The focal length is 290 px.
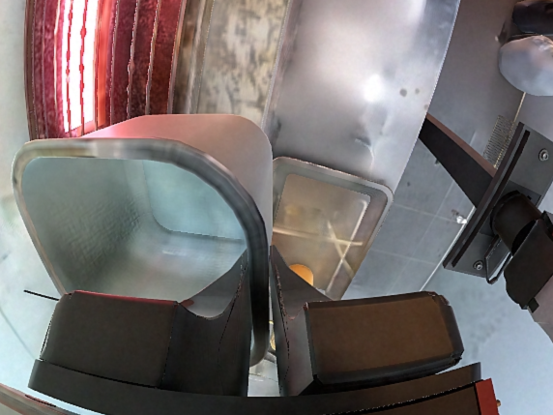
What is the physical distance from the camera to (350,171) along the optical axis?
19.24 inches

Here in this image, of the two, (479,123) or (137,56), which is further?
(479,123)

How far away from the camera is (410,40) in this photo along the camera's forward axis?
1.178ft

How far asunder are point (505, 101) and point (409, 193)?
26.12 inches

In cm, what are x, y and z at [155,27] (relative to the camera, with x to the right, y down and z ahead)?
(-10.0, -14.6, 19.5)

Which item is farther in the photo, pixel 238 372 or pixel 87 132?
pixel 87 132

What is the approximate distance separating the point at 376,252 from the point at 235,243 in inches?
57.11

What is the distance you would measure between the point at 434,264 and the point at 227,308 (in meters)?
1.754

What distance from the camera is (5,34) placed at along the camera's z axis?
0.214m

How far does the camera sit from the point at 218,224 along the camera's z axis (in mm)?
218

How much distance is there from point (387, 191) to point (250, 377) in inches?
31.91

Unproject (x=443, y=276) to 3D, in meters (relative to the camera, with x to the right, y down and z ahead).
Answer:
(0.934, 0.394, 1.443)

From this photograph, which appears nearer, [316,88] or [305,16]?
[305,16]

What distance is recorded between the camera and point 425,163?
4.041 ft

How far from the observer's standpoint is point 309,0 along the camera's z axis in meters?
0.353

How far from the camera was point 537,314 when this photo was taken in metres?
0.179

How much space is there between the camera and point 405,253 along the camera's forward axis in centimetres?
151.2
